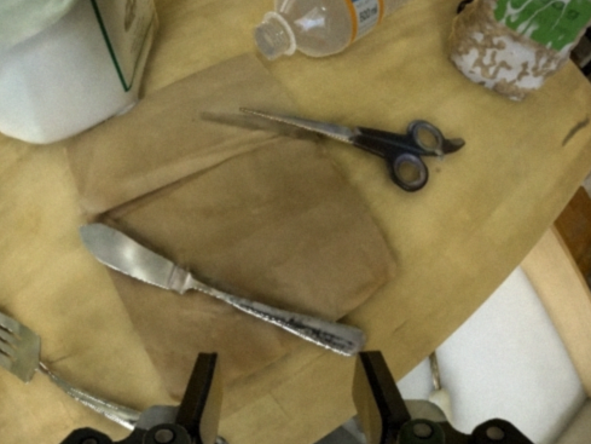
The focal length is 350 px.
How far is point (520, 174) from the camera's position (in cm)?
24.6

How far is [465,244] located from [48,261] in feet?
0.971

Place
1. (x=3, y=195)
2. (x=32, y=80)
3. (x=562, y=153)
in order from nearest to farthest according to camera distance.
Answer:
(x=32, y=80) → (x=3, y=195) → (x=562, y=153)

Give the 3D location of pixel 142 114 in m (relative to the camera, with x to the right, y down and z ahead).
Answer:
(-0.115, -0.082, 0.235)

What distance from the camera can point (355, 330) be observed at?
0.200 metres

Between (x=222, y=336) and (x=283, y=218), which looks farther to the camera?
(x=283, y=218)

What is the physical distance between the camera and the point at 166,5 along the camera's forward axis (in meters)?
0.277

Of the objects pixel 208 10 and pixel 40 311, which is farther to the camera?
pixel 208 10

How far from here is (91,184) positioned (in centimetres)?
21.5

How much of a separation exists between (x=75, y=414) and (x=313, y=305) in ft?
0.581

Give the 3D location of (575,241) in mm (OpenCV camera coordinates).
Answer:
(1297, 76, 1234)

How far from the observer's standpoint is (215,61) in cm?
25.6

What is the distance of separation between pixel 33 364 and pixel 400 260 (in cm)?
26.3

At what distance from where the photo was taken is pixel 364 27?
0.230m

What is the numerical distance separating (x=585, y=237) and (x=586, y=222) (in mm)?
86

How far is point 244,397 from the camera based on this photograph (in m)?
0.187

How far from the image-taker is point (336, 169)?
23.0 cm
